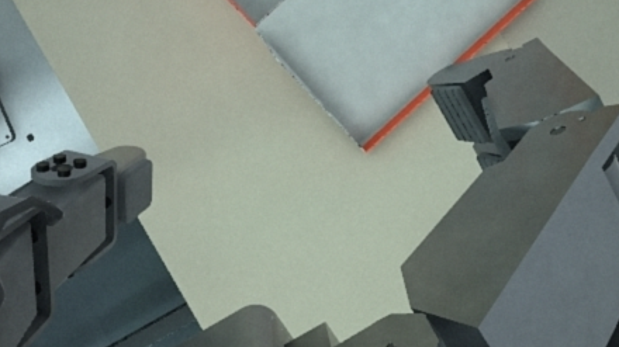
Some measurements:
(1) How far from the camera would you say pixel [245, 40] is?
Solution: Around 48.6 cm.
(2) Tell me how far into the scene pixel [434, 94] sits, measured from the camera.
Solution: Around 16.3 cm.
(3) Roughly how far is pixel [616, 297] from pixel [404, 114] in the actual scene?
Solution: Around 39.3 cm.
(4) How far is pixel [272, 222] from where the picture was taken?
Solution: Around 50.6 cm.
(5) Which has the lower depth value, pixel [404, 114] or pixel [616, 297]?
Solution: Pixel [616, 297].
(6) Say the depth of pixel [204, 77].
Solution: Around 49.1 cm.
